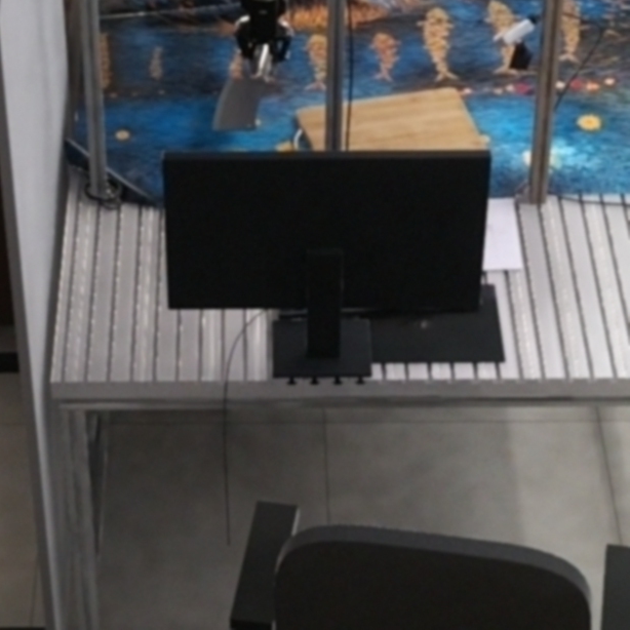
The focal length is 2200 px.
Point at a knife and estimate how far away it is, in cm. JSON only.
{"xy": [237, 102], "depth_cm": 436.1}
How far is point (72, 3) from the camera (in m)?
4.887
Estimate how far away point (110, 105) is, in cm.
445.1
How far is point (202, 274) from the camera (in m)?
3.748
